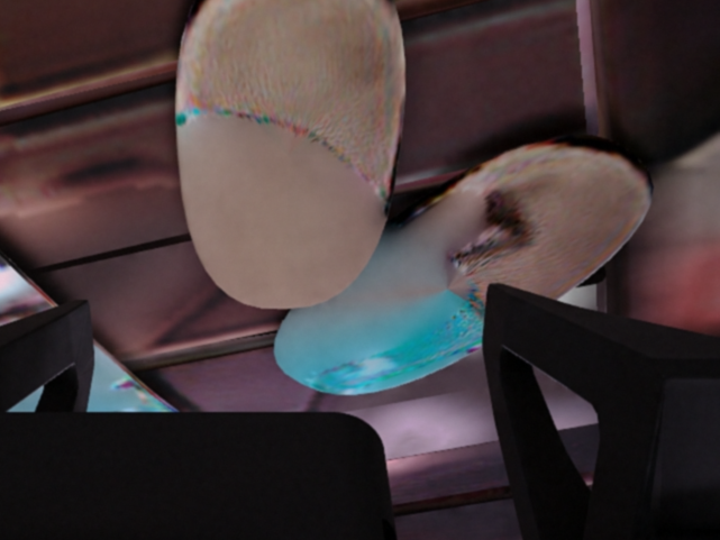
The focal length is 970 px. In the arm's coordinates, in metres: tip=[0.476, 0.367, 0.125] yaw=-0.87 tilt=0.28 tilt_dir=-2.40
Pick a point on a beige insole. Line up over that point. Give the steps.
Beige insole: pixel (324, 98)
Spot straight below the gripper: (284, 103)
Error right in the picture: about 0.009 m
Error up in the picture: about 0.001 m
Picture right, in the arm's axes = (cos(yaw), sin(yaw)) = (cos(-0.87), sin(-0.87)) = (0.645, -0.764)
Picture up, in the arm's axes = (-sin(yaw), cos(yaw)) = (0.764, 0.645)
Move = error right * picture right + error up * picture up = 0.009 * (0.645, -0.764) + 0.001 * (0.764, 0.645) = (0.007, -0.006) m
Goal = tip + move = (0.476, 0.367) + (0.007, -0.006) = (0.483, 0.361) m
Distance to move = sqrt(0.007^2 + (-0.006)^2) = 0.009 m
Lined up before moving (within 0.02 m)? 0.009 < 0.02, so yes
